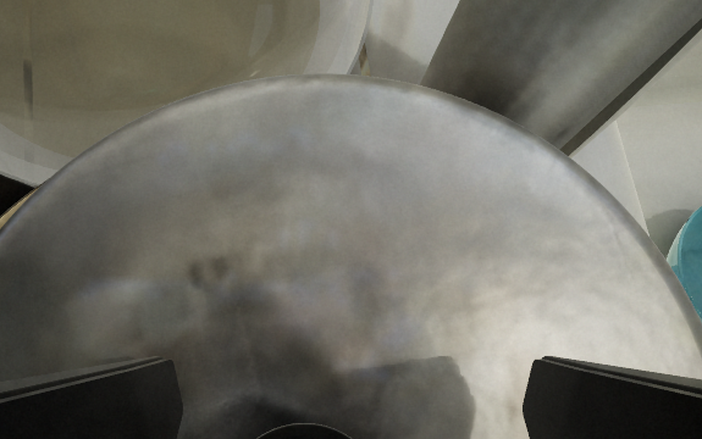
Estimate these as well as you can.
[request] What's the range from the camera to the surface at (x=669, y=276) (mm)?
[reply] 123mm.
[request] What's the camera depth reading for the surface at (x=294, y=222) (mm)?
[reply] 122mm.
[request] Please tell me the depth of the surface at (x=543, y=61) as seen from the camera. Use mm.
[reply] 132mm.
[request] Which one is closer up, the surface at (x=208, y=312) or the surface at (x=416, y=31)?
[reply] The surface at (x=208, y=312).
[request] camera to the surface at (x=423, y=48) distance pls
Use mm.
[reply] 232mm.
